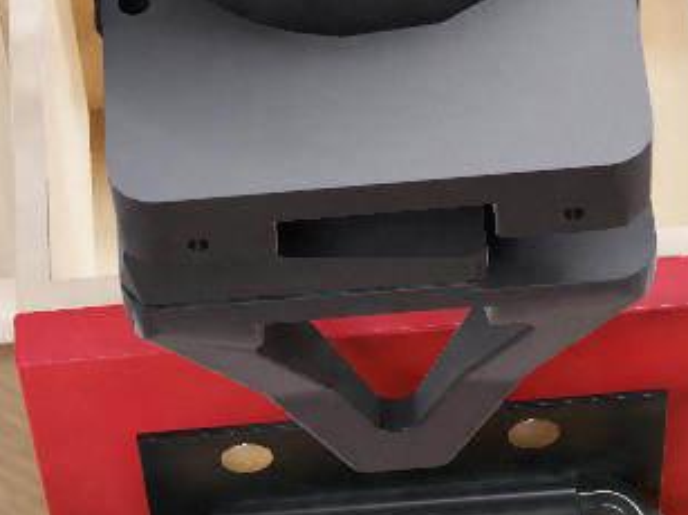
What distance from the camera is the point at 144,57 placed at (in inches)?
16.01

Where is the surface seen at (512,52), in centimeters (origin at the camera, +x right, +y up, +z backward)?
(2.0, 2.5, -40.4)

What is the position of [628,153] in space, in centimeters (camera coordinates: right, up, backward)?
(3.3, 1.2, -39.4)

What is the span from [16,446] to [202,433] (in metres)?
0.095

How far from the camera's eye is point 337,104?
40.1cm

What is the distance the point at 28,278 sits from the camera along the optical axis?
501 millimetres

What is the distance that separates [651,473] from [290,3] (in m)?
0.150

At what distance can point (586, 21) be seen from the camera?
406 millimetres

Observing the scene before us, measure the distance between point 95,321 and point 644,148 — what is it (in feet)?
0.415

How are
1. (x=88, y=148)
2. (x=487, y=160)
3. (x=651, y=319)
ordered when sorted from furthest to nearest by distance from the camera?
(x=88, y=148)
(x=651, y=319)
(x=487, y=160)

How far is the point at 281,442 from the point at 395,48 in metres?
0.120

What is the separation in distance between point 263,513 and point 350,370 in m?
0.058

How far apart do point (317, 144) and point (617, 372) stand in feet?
0.398

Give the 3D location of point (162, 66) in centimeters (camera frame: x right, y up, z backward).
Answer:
(-2.2, 2.3, -40.6)

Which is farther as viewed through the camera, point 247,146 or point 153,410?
point 153,410

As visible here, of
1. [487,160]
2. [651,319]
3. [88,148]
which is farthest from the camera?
[88,148]

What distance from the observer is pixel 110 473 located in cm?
51.8

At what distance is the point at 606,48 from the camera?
404 mm

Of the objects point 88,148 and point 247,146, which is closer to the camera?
point 247,146

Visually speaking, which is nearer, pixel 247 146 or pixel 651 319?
pixel 247 146

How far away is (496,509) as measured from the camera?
0.521m

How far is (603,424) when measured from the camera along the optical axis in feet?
1.688

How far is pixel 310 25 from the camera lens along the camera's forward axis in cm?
40.6
